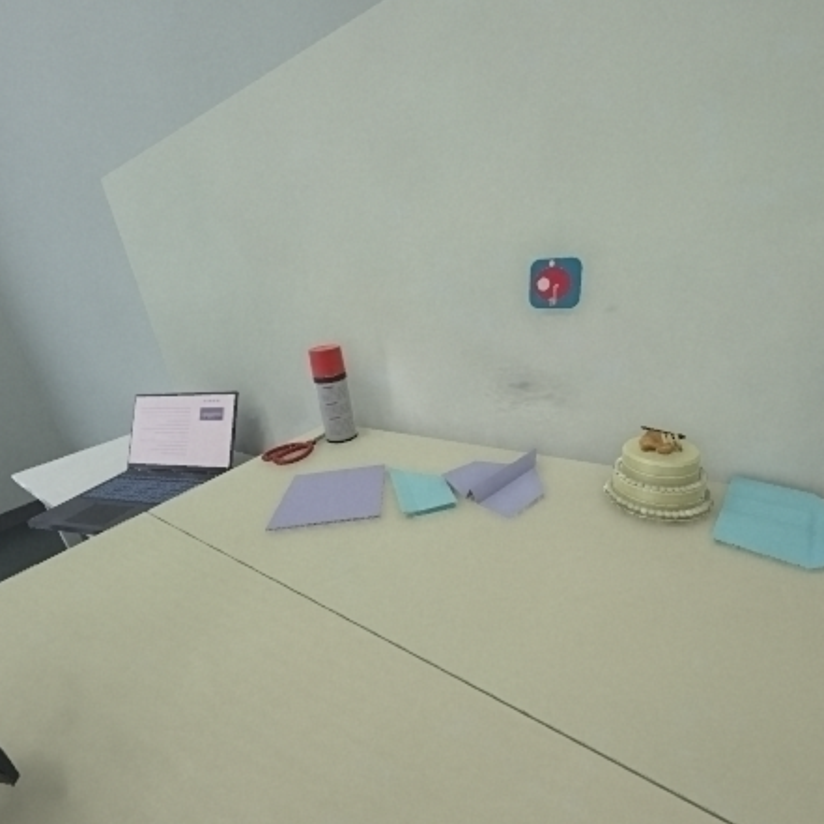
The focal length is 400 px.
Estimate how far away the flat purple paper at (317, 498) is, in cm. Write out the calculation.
Real size ≈ 14.5 cm
Edges: (280, 503), (382, 490)
Size in pixels = √((382 − 280)² + (503 − 490)²) = 103 px
Depth = focal length × real size / size in pixels = 400 × 14.5 / 103 = 56.3 cm
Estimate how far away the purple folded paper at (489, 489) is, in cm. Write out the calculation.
Real size ≈ 10.6 cm
Edges: (463, 495), (539, 480)
Size in pixels = √((539 − 463)² + (495 − 480)²) = 77 px
Depth = focal length × real size / size in pixels = 400 × 10.6 / 77 = 55.1 cm
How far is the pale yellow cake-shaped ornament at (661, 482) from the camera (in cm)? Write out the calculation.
Real size ≈ 9.7 cm
Edges: (654, 519), (672, 433)
Size in pixels = √((672 − 654)² + (519 − 433)²) = 88 px
Depth = focal length × real size / size in pixels = 400 × 9.7 / 88 = 44.1 cm
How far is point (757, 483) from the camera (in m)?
0.470
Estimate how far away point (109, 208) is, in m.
1.104
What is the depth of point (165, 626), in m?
0.380
